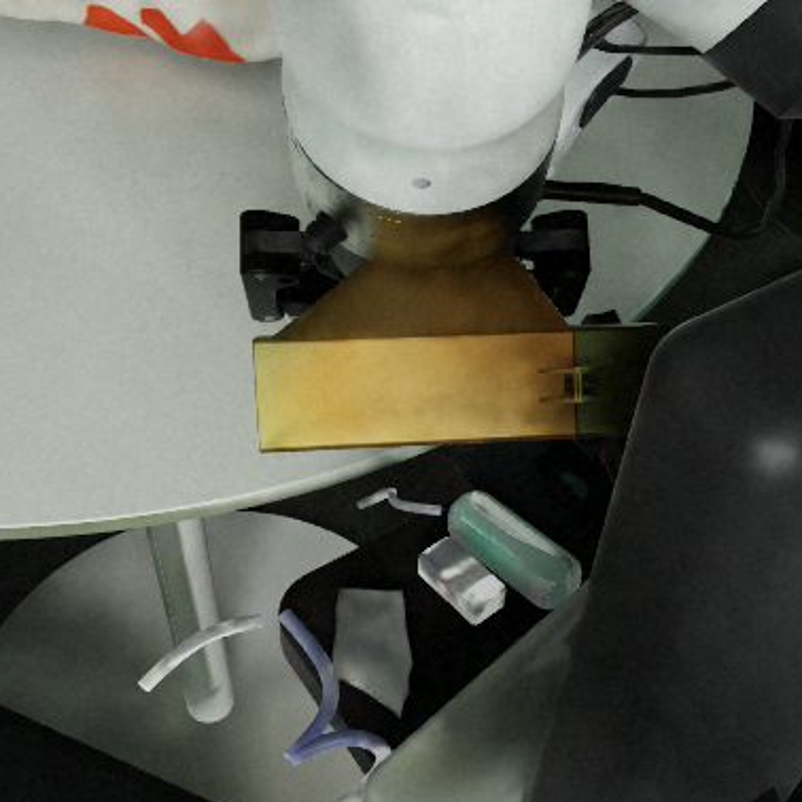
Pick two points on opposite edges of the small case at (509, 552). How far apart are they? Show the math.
True size ≈ 2.5 cm
Opposite edges: (495, 572), (530, 526)
Apparent size = √((530 − 495)² + (572 − 526)²) = 58 px
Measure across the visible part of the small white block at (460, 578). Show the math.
True size ≈ 3.9 cm
Opposite edges: (428, 548), (494, 610)
Apparent size = √((494 − 428)² + (610 − 548)²) = 91 px
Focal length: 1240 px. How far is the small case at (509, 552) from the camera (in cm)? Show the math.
Depth = focal length × true size ÷ apparent size = 1240 × 2.5 ÷ 58 = 53.4 cm
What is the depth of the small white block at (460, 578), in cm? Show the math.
Depth = focal length × true size ÷ apparent size = 1240 × 3.9 ÷ 91 = 53.1 cm
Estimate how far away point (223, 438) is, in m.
0.605
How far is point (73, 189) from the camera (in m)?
0.701
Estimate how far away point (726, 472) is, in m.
0.240
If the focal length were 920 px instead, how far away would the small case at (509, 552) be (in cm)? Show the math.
Depth = focal length × true size ÷ apparent size = 920 × 2.5 ÷ 58 = 39.7 cm
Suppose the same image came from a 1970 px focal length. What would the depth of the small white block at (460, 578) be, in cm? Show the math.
Depth = focal length × true size ÷ apparent size = 1970 × 3.9 ÷ 91 = 84.4 cm
